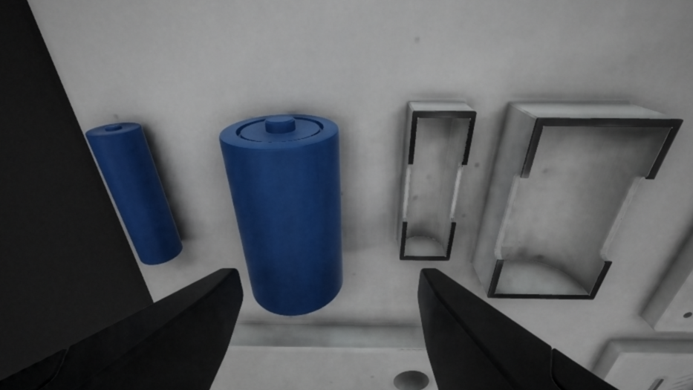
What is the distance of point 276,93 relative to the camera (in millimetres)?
105

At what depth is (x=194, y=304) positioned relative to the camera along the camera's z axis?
0.063 metres

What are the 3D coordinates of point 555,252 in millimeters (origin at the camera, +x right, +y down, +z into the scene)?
(82, 23, 124)

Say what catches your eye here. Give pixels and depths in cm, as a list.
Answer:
- thick blue cylinder (295, 218): 8.8 cm
- thin blue cylinder (149, 221): 11.4 cm

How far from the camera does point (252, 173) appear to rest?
82 millimetres

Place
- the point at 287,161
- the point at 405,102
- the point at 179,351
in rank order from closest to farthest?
the point at 179,351, the point at 287,161, the point at 405,102

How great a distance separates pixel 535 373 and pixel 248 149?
0.232ft

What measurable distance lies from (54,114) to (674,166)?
219 millimetres

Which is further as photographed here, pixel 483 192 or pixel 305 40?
pixel 483 192

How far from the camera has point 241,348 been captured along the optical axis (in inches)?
5.67

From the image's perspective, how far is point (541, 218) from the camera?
12.1 centimetres

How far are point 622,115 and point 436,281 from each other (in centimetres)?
7.1

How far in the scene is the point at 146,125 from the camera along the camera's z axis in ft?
0.366

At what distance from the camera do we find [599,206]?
107 mm

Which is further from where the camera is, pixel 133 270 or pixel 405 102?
pixel 133 270

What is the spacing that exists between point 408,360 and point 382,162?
0.305 ft

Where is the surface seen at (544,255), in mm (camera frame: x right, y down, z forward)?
(80, 25, 127)

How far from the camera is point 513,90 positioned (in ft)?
0.330
